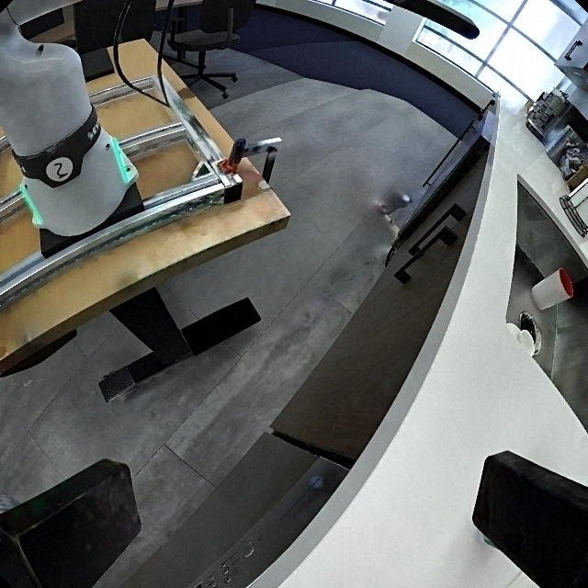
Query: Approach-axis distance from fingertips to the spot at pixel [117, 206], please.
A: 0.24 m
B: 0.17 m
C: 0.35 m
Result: A
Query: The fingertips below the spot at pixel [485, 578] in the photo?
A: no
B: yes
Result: A
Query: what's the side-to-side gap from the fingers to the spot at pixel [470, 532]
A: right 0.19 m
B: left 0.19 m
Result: A
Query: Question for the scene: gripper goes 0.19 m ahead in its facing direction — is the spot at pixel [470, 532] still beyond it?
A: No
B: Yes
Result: A
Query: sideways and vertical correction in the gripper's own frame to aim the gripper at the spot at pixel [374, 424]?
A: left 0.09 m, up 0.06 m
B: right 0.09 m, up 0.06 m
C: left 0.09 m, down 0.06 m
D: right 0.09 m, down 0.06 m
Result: D
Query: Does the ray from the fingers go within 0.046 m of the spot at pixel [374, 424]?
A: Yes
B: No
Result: B
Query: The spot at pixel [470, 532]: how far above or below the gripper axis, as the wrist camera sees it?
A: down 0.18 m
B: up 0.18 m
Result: A
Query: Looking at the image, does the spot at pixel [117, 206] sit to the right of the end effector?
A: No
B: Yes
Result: A
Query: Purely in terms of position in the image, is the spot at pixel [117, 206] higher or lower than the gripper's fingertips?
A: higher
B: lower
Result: A
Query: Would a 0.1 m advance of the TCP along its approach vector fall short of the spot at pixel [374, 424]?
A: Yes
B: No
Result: A
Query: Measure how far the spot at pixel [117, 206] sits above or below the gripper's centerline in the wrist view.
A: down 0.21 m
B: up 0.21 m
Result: B
